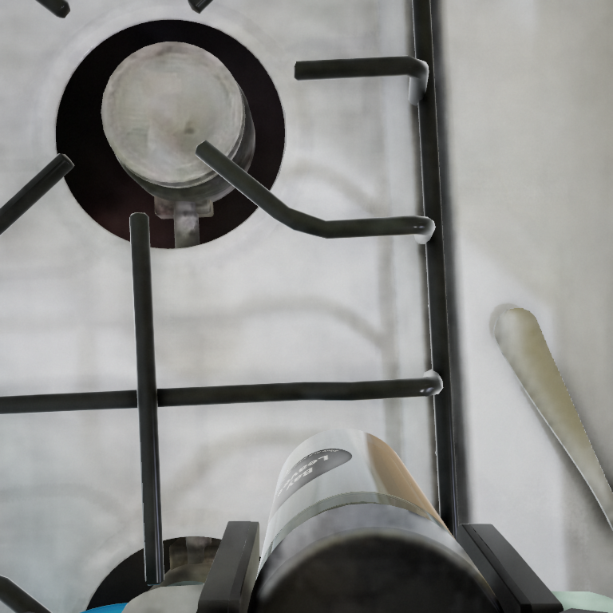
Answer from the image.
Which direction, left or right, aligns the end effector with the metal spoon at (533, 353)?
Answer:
Pretty sure it's right.
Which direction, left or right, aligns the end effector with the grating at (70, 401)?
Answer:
Pretty sure it's left.
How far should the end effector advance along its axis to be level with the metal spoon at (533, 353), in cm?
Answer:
Approx. 10.2 centimeters.
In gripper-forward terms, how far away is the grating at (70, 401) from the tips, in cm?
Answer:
8.3 centimeters more.
